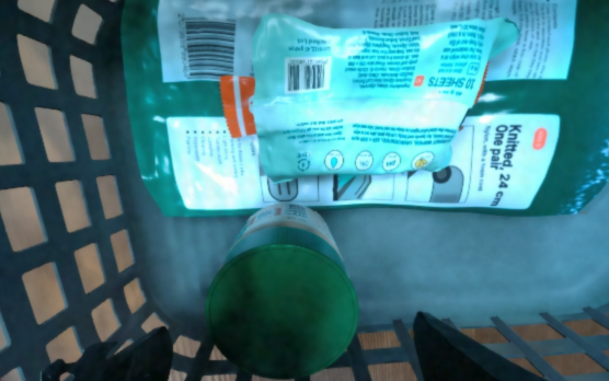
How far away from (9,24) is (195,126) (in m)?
0.081

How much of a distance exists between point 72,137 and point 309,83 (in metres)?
0.125

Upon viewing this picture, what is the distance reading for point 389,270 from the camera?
18.9cm

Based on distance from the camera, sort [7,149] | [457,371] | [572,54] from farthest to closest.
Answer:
[7,149] → [572,54] → [457,371]

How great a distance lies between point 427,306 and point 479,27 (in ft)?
0.595

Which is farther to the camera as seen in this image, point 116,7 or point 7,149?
point 7,149

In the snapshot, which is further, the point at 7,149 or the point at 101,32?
the point at 7,149

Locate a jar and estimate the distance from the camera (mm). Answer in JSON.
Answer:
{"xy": [305, 221], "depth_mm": 125}

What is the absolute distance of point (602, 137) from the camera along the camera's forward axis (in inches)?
6.20

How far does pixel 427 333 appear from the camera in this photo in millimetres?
82

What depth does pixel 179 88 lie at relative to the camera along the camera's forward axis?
14.3cm

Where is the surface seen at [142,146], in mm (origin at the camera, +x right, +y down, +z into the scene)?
(-100, -27, 143)

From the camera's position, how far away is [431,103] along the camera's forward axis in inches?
5.11

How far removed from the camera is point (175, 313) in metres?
0.172

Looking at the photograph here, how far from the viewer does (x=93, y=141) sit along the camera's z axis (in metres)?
0.184

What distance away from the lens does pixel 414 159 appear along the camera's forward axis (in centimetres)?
14.2

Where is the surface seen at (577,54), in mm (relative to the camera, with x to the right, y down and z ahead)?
(157, -78, 152)

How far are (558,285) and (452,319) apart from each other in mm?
92
